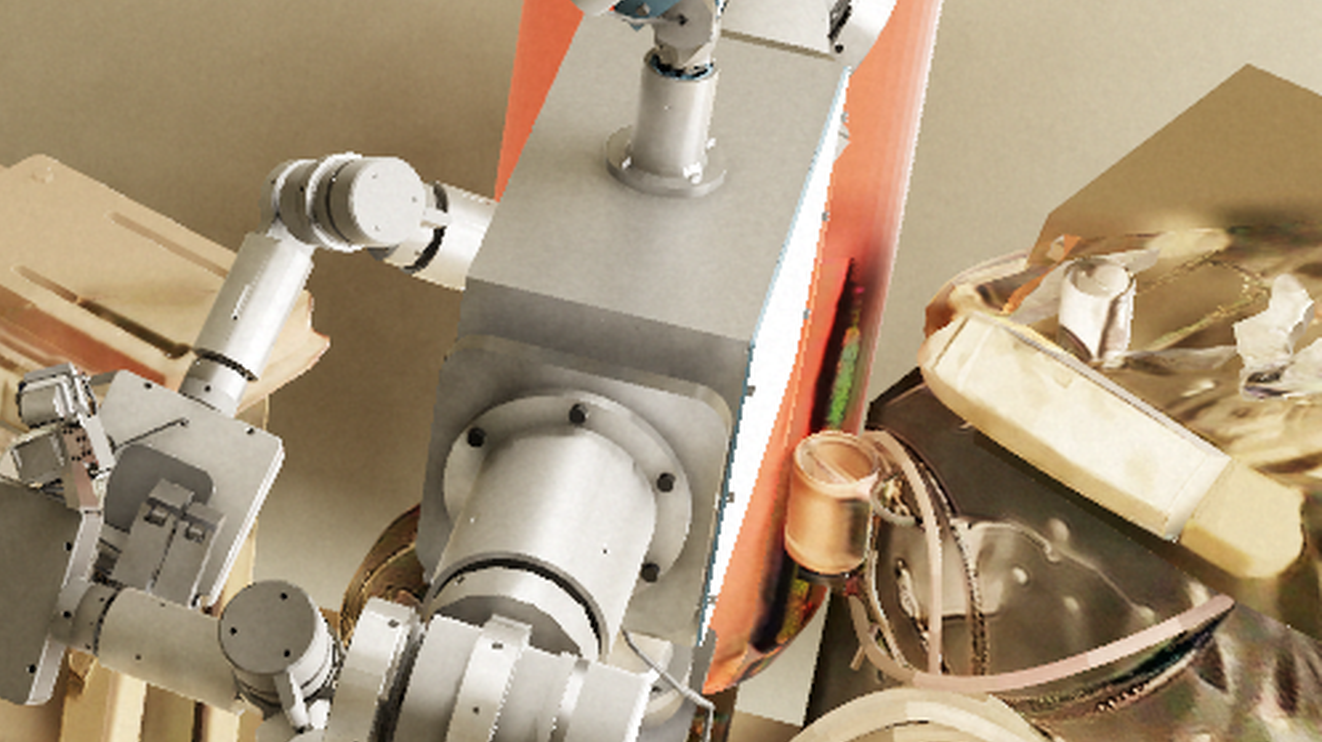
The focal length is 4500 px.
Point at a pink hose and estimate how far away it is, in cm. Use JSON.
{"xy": [926, 511], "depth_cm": 403.9}
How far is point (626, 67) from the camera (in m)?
2.71
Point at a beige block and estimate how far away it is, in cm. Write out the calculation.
Pixel: (1123, 453)
Edges: (933, 333), (1196, 503)
Size in the image = √((1196 - 933)² + (503 - 333)²) = 313 px
Actual size ≈ 27.3 cm
Depth = focal length · actual size / size in the image = 4500 · 27.3 / 313 = 392.5 cm
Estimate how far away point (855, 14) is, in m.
2.97
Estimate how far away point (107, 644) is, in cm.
267.5
